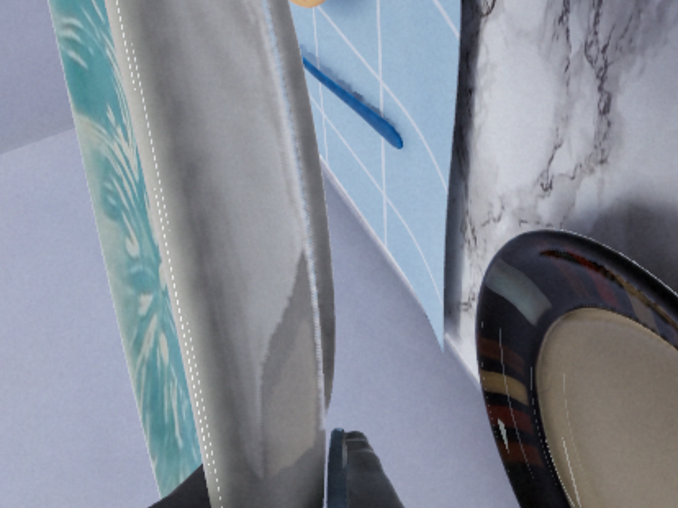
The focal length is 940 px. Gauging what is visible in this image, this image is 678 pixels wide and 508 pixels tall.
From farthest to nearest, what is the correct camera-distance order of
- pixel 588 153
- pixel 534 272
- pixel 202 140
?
pixel 534 272, pixel 588 153, pixel 202 140

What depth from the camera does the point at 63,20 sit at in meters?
0.267

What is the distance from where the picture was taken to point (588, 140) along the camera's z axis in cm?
32.1

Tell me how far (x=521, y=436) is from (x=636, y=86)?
0.190m

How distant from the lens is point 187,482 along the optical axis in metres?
0.110

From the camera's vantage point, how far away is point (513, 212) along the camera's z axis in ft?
1.296

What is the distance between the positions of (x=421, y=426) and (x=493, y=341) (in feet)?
0.554

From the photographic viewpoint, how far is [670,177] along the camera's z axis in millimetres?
286

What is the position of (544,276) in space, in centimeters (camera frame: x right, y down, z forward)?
(7.5, 0.8, 34.1)

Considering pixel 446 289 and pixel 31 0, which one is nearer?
pixel 446 289

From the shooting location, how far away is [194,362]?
0.084 meters

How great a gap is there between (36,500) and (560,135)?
0.382m

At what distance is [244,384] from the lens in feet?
0.287

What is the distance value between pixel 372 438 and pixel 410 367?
0.181ft

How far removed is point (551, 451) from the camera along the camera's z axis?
1.339 ft

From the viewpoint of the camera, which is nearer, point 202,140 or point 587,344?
point 202,140

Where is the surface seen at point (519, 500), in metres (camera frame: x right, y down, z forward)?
(0.084, 0.115, 0.433)
